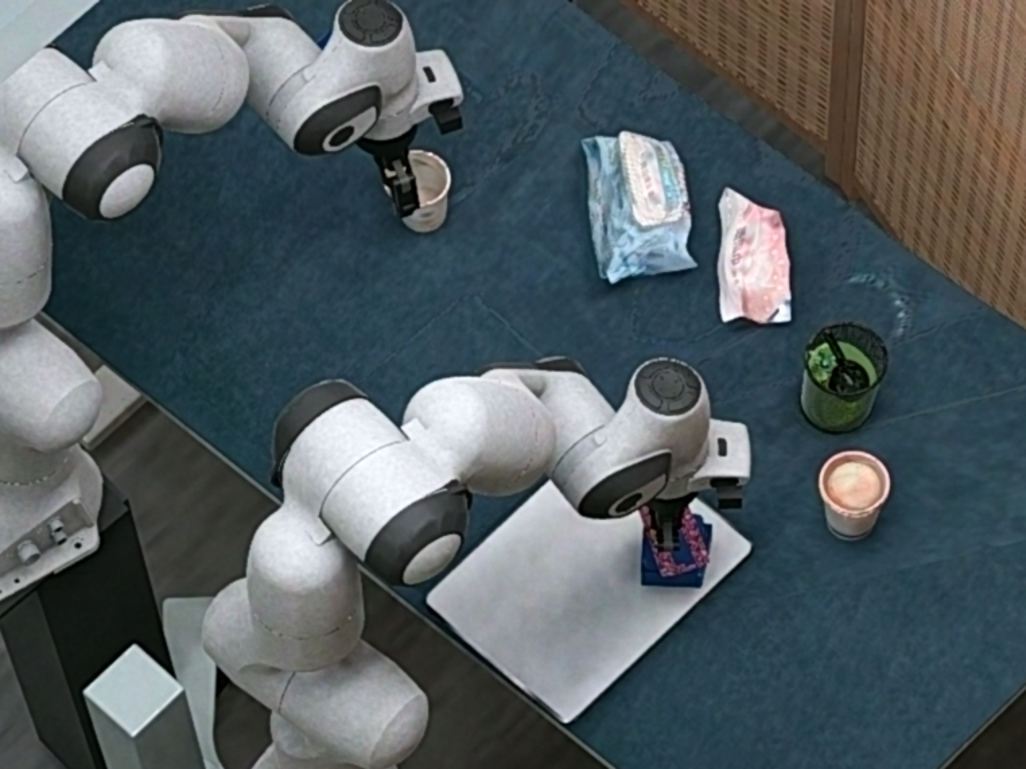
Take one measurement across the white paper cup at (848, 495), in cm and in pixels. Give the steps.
Physical span ~ 7.2 cm
Opposite edges: (821, 495), (887, 495)
Span in the image = 887 - 821 = 66 px
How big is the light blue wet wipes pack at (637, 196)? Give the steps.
Physical span ~ 16.8 cm
Opposite edges: (628, 132), (648, 274)
Span in the image = sqrt((648 - 628)**2 + (274 - 132)**2) = 143 px
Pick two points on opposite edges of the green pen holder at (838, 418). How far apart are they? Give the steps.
Physical span ~ 13.4 cm
Opposite edges: (821, 432), (858, 323)
Span in the image = sqrt((858 - 821)**2 + (432 - 323)**2) = 115 px
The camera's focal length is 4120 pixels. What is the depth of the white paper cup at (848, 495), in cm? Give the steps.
Distance from the camera = focal length * physical span / span in the image = 4120 * 7.2 / 66 = 449.5 cm
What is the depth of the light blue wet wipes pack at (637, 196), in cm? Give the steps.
Distance from the camera = focal length * physical span / span in the image = 4120 * 16.8 / 143 = 484.0 cm
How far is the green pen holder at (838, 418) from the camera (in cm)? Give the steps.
Distance from the camera = focal length * physical span / span in the image = 4120 * 13.4 / 115 = 480.1 cm
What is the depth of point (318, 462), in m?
3.86
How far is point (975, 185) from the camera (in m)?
5.11
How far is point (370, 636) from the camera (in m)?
5.32
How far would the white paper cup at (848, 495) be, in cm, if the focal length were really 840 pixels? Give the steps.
Distance from the camera = focal length * physical span / span in the image = 840 * 7.2 / 66 = 91.6 cm
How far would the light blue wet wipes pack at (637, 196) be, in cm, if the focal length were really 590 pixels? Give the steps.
Distance from the camera = focal length * physical span / span in the image = 590 * 16.8 / 143 = 69.3 cm
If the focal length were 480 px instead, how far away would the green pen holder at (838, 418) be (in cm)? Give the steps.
Distance from the camera = focal length * physical span / span in the image = 480 * 13.4 / 115 = 55.9 cm
